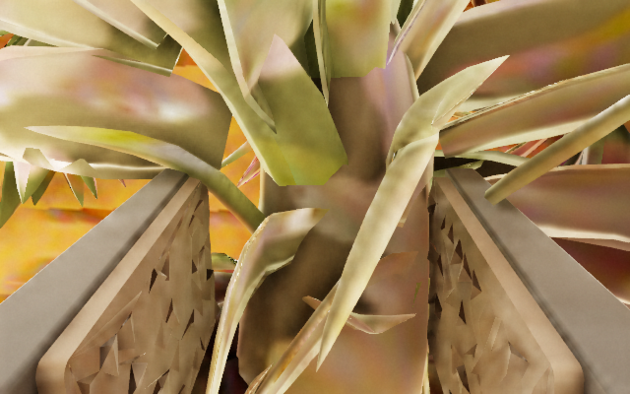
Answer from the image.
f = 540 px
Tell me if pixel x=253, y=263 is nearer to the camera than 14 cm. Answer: Yes.
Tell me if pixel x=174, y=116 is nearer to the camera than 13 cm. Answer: Yes.
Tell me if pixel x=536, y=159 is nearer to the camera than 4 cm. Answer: No.
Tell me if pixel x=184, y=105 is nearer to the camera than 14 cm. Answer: Yes.
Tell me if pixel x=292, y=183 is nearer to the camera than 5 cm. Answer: No.
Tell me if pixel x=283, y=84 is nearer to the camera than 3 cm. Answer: No.
